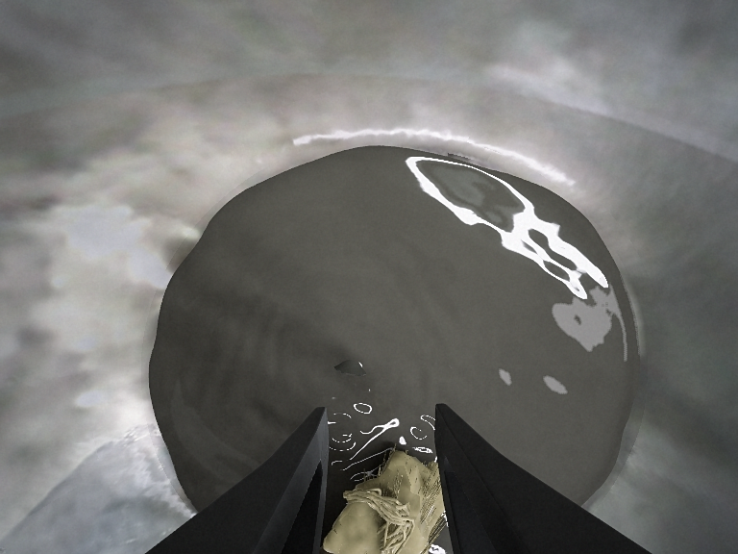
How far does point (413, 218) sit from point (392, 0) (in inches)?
2.60

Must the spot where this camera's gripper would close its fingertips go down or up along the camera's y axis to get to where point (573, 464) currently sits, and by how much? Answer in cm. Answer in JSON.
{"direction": "down", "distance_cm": 3.5}

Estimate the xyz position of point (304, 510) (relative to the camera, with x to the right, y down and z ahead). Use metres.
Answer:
(-0.016, 0.058, 0.090)

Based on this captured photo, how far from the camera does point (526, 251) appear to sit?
13.7 centimetres

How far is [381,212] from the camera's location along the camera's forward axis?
5.31 inches

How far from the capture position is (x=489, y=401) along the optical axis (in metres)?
0.149

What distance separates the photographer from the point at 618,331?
14.2 centimetres

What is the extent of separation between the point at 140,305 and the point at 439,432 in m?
0.115

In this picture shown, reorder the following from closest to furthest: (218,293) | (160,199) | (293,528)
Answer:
(293,528) → (160,199) → (218,293)

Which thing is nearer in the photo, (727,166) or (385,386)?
(727,166)

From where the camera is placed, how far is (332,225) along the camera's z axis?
5.33 inches

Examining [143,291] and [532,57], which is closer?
[532,57]

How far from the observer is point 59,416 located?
124 millimetres

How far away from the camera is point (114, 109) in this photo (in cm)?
9.3

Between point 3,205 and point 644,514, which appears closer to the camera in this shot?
point 3,205

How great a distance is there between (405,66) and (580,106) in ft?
0.172

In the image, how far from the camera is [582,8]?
0.085 meters

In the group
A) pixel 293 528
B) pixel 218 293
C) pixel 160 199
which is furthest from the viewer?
pixel 218 293

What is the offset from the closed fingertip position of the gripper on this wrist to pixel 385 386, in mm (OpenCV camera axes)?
(3, 0, 37)

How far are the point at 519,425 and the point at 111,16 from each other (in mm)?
181

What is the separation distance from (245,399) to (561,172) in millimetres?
147

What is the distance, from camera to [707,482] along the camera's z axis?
0.430 feet

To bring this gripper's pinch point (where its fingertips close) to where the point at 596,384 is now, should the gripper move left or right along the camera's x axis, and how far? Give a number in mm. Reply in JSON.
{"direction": "right", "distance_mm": 89}

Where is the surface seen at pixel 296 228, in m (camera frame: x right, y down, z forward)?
(-0.027, -0.018, 0.135)

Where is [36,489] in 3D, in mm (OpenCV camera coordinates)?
(-110, 70, 120)

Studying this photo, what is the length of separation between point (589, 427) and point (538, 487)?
0.368ft

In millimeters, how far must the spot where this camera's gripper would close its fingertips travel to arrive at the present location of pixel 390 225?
68
